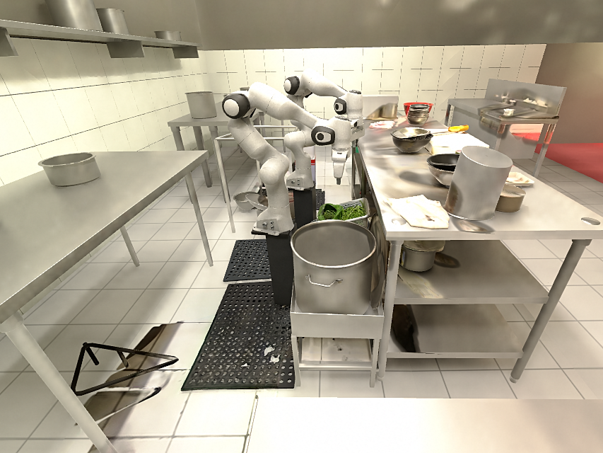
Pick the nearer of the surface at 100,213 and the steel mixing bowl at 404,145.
the surface at 100,213
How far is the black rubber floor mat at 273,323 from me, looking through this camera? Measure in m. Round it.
about 1.7 metres
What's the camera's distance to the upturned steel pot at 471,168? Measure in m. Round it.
about 0.9 metres
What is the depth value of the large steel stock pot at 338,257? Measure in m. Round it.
about 1.5 metres
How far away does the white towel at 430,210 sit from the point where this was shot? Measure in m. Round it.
about 1.0 metres
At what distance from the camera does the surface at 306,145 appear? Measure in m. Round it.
about 2.0 metres
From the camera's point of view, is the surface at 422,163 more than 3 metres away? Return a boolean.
false
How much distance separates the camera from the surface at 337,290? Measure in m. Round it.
about 1.1 metres
